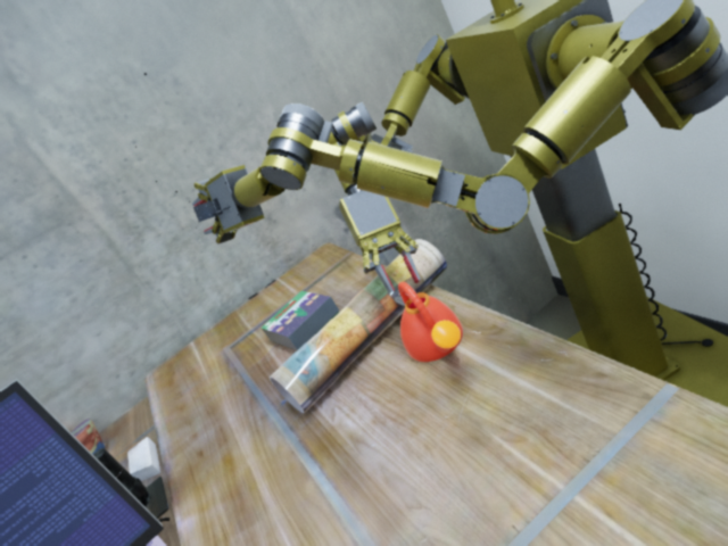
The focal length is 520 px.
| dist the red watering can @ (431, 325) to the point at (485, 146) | 4 feet |
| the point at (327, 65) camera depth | 6 feet |
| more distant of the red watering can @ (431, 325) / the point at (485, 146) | The point at (485, 146) |
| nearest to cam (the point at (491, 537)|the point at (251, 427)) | The point at (491, 537) |
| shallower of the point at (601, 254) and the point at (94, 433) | The point at (601, 254) |
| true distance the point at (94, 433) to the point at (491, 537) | 4 feet |
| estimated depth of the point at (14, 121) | 5 feet |
